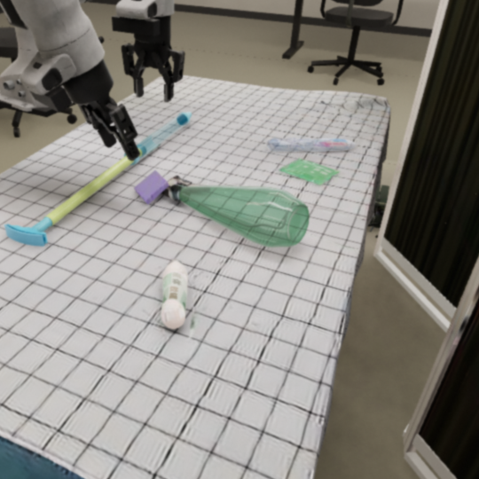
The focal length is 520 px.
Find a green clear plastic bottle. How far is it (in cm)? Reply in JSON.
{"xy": [242, 208], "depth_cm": 81.2}
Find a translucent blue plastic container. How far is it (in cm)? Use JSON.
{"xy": [274, 144], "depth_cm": 117.0}
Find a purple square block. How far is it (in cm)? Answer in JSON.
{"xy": [146, 192], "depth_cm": 95.8}
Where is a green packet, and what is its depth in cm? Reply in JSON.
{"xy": [314, 175], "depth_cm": 106.7}
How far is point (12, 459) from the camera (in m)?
0.520
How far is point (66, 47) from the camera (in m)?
0.734
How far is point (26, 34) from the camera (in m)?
1.245
